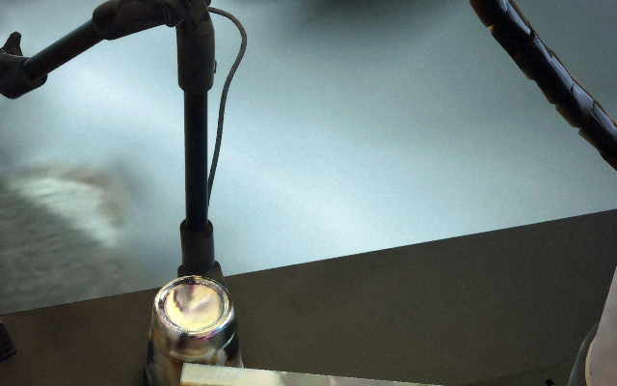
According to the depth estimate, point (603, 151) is thirty-nine centimetres from the camera.
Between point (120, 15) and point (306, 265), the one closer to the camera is point (120, 15).
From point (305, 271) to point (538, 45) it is sixty-one centimetres.
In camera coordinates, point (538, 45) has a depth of thirty-six centimetres.
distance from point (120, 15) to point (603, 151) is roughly forty-six centimetres
